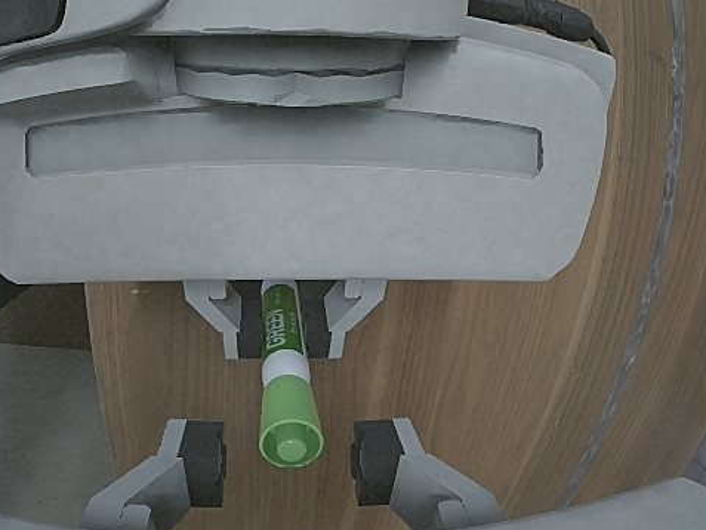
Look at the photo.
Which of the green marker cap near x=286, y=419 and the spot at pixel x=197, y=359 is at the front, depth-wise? the green marker cap near x=286, y=419
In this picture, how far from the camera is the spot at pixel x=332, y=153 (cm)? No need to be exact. about 11 centimetres
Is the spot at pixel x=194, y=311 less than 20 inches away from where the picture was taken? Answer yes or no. yes
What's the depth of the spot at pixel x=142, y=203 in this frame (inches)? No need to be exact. about 4 inches
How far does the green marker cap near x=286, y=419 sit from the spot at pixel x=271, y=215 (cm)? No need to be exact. about 5 centimetres
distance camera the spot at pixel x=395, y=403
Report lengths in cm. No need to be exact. about 34 centimetres
